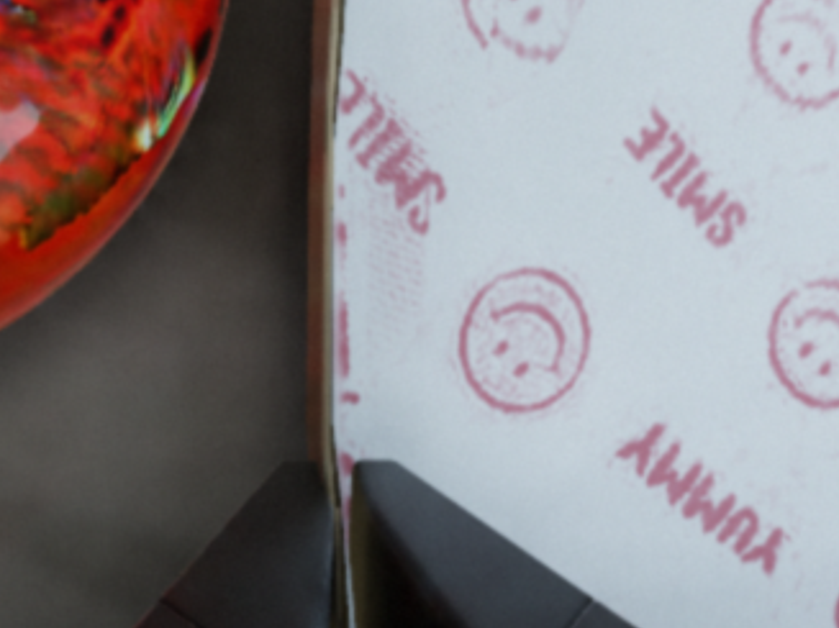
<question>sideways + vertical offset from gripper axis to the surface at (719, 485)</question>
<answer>right by 5.2 cm; down by 1.5 cm</answer>
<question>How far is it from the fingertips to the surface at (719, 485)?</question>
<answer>6.2 cm</answer>
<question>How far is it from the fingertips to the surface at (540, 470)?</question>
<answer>3.7 cm</answer>
